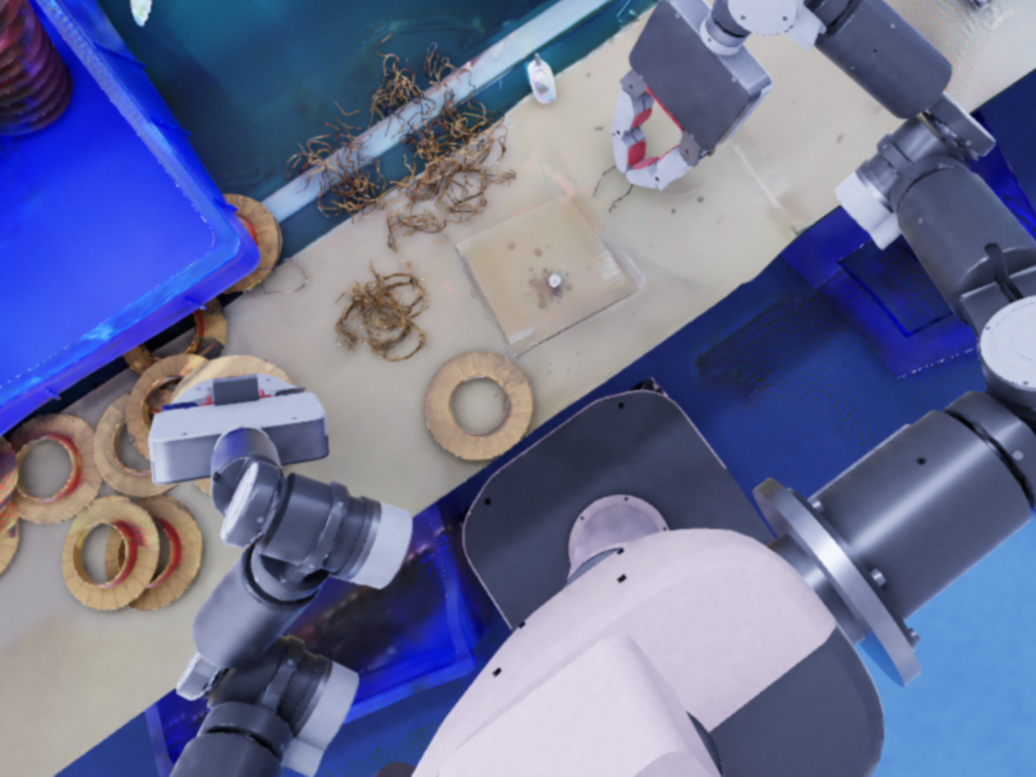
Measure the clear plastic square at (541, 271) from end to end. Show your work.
Actual span ≈ 17.0 cm
Edge pixels: (485, 301), (601, 240)
Span in pixels = √((601 − 485)² + (301 − 240)²) = 131 px
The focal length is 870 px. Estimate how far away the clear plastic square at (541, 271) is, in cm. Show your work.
Distance from the camera = focal length × actual span ÷ span in pixels = 870 × 17.0 ÷ 131 = 112.9 cm
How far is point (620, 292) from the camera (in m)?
1.12
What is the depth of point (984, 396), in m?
0.64
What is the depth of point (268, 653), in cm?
75.2
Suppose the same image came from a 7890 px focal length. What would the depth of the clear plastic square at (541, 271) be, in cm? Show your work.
Distance from the camera = focal length × actual span ÷ span in pixels = 7890 × 17.0 ÷ 131 = 1023.9 cm
